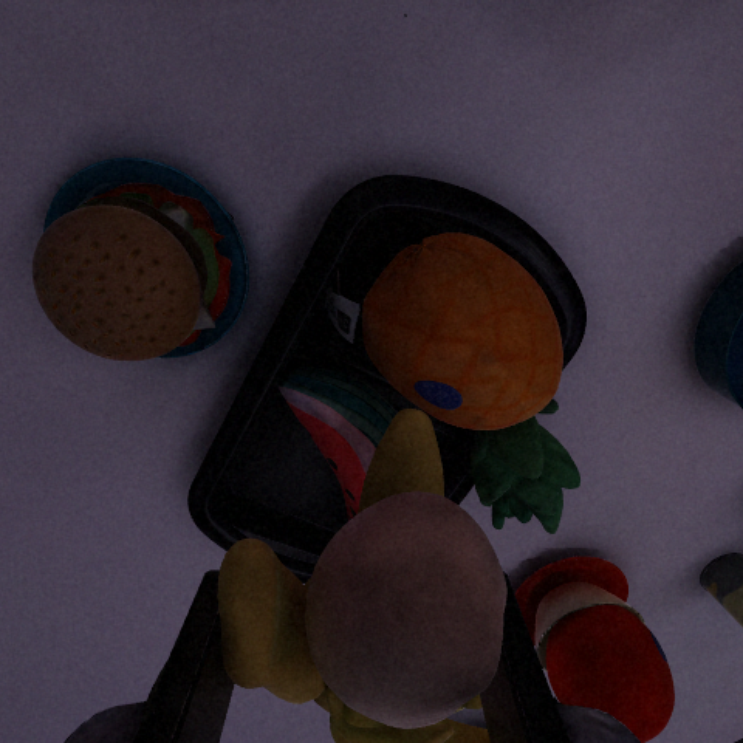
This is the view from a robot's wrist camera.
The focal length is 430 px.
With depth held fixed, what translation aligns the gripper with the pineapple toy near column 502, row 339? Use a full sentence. For the TCP to aim directly at the pineapple toy near column 502, row 339, the required in-plane correction is 56 millimeters right and 32 millimeters up.
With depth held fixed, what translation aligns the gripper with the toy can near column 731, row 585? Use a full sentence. For the TCP to aim directly at the toy can, the required in-plane correction is 288 millimeters right and 197 millimeters down.
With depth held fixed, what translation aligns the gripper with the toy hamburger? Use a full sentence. For the TCP to aim directly at the toy hamburger, the required in-plane correction is 101 millimeters left and 56 millimeters up.
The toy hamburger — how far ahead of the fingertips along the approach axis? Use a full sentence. The gripper's remaining advance to be level with the toy hamburger is 94 millimeters.
